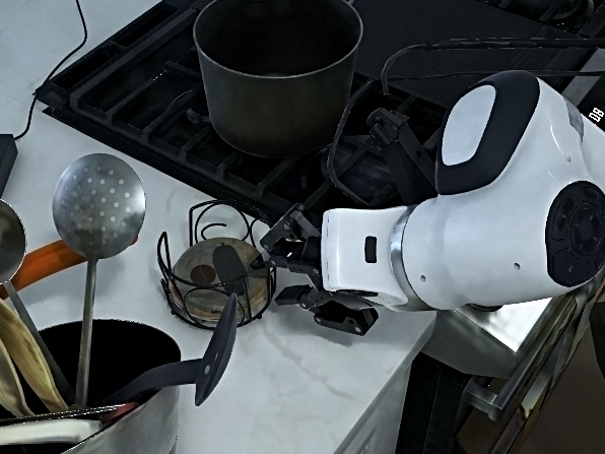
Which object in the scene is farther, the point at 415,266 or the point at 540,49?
the point at 540,49

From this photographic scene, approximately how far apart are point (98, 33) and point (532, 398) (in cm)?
102.8

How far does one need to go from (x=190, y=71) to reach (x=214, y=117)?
153mm

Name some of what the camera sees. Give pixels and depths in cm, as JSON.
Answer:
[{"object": "cast iron grate", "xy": [275, 203], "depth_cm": 100.9}, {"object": "dark grey saucepan", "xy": [293, 82], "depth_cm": 94.8}, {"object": "wire caddy", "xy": [270, 283], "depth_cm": 90.6}]

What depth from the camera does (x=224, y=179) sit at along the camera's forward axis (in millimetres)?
1037

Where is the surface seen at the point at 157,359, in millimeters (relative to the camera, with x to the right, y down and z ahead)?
(-126, 115, 758)

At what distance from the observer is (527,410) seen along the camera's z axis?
1663 mm

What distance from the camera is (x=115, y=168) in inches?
27.47

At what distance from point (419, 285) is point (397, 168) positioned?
0.417 feet

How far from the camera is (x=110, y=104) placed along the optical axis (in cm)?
118.2

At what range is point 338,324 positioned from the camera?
2.731 feet

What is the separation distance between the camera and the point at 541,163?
62.4cm

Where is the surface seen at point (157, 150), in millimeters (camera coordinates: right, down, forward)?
(-178, -94, 1077)

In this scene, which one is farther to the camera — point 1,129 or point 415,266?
point 1,129

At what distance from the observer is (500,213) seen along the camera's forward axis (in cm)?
61.4

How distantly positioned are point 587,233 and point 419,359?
17.38 inches

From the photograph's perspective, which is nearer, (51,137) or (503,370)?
(503,370)

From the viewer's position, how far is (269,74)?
1.145m
